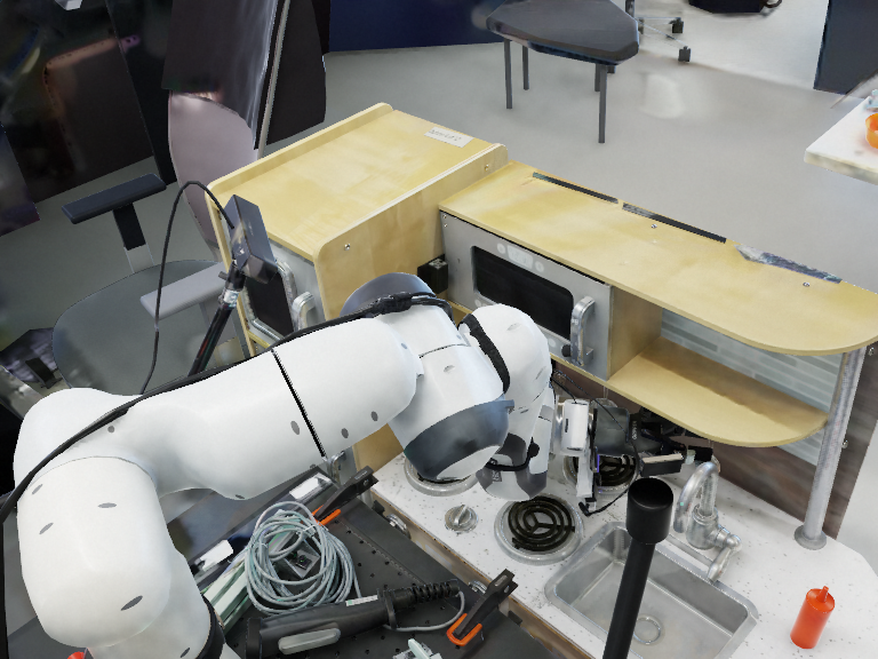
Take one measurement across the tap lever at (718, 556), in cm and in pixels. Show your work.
Physical size ≈ 7.1 cm
Edge pixels: (706, 575), (734, 534)
Size in the image = √((734 - 706)² + (575 - 534)²) = 50 px
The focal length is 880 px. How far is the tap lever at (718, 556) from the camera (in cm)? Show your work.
Distance from the camera = focal length × physical size / size in the image = 880 × 7.1 / 50 = 125.0 cm
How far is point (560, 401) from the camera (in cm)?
130.2
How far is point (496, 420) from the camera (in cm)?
83.6
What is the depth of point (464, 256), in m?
1.33
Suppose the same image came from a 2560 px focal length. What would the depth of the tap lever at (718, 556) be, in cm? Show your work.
Distance from the camera = focal length × physical size / size in the image = 2560 × 7.1 / 50 = 363.5 cm
